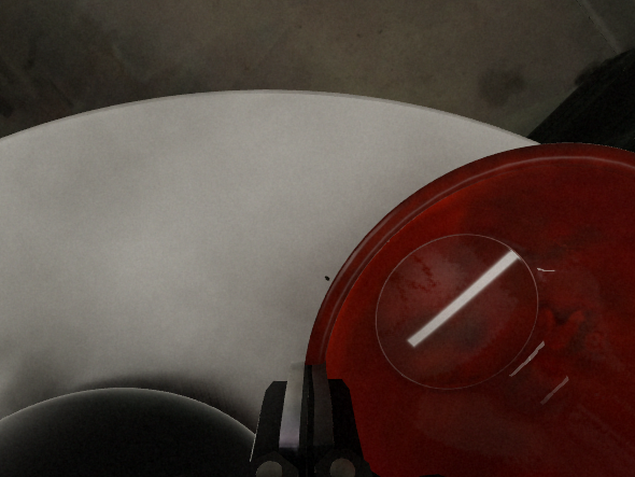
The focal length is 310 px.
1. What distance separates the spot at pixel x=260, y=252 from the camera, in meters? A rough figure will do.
Its depth is about 0.19m.
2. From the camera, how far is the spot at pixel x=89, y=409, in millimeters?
The depth is 155mm.
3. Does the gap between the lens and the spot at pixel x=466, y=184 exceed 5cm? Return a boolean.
true
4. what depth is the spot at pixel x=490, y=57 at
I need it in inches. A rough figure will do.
35in or so.
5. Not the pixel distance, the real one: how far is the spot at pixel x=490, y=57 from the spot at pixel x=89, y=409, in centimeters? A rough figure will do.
112cm
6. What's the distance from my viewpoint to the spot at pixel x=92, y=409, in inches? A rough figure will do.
Approximately 6in.
